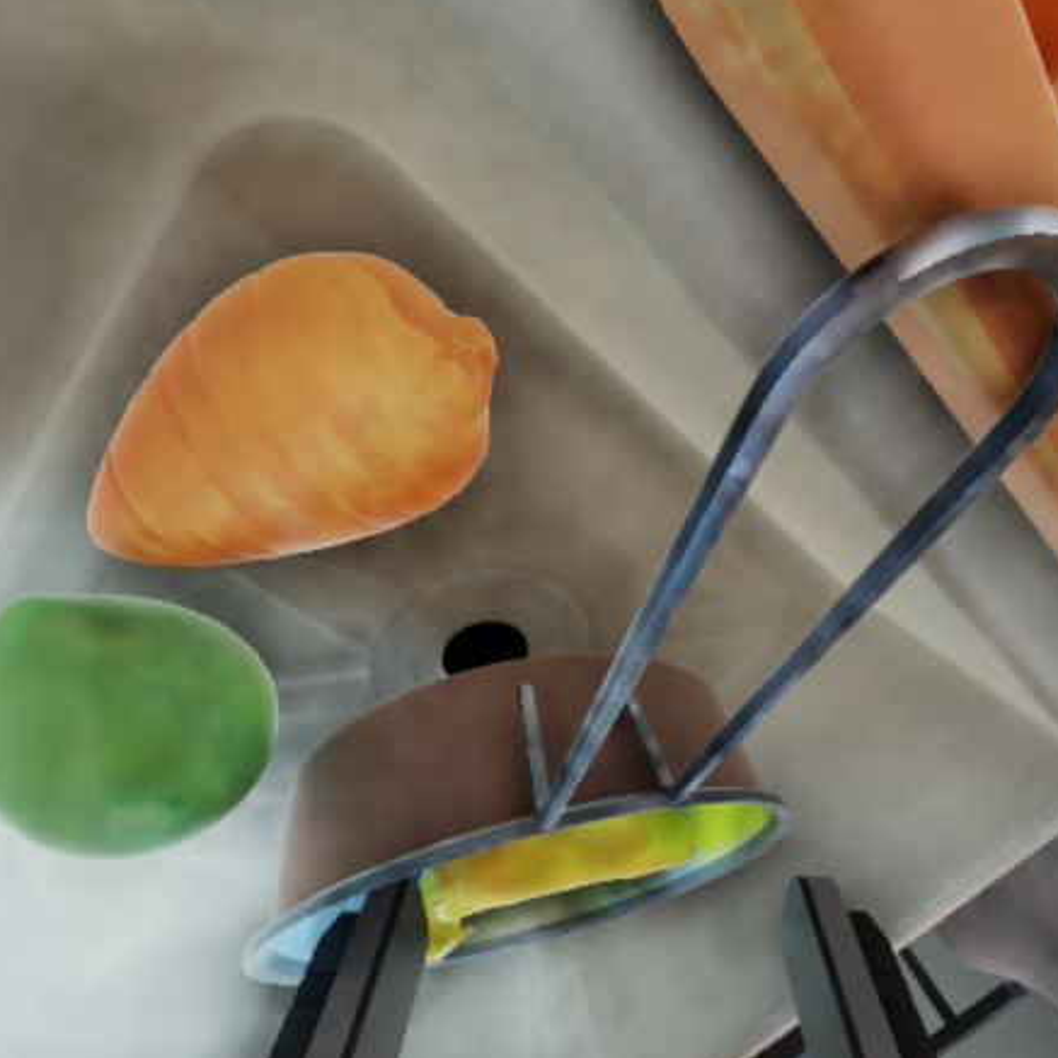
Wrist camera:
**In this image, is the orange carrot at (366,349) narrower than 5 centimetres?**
yes

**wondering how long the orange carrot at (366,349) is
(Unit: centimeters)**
The longest measurement of the orange carrot at (366,349) is around 4.4 centimetres.

